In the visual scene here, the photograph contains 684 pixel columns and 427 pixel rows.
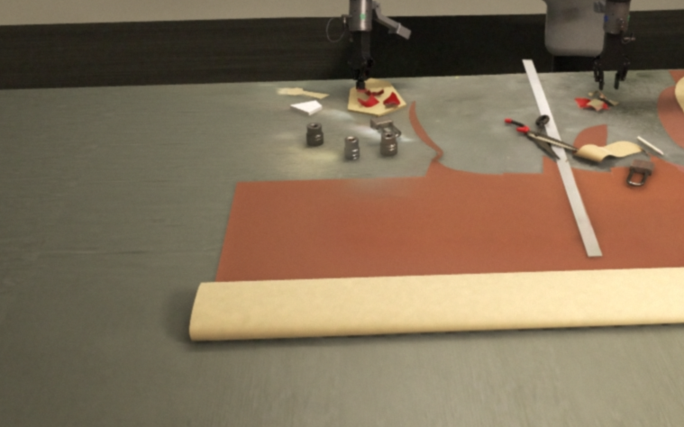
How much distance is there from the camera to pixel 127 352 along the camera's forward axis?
1.497 m

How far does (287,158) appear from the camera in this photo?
81.46 inches

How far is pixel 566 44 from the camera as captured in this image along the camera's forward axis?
2.483m

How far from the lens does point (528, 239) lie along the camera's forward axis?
1.733 m

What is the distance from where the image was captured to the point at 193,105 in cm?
235.1

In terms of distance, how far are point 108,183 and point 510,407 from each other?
3.518 ft

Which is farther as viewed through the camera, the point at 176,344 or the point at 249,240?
the point at 249,240

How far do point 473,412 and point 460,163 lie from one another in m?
0.791

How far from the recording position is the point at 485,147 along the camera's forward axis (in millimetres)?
2077

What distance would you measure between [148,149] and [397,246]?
0.731m

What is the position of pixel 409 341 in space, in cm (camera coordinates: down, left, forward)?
(21.1, -11.1, 148.6)

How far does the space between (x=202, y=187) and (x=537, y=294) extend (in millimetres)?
801

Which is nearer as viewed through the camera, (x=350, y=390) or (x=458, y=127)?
(x=350, y=390)

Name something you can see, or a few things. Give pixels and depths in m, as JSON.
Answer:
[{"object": "terracotta-pink sheet", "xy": [668, 264], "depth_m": 1.639}, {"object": "long white ruler", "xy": [572, 186], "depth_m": 1.896}]

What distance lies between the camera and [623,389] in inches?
53.72

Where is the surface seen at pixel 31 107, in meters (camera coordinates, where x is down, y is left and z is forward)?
(-0.277, 0.812, 2.385)

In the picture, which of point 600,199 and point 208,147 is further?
point 208,147

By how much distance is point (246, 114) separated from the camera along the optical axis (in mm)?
2288
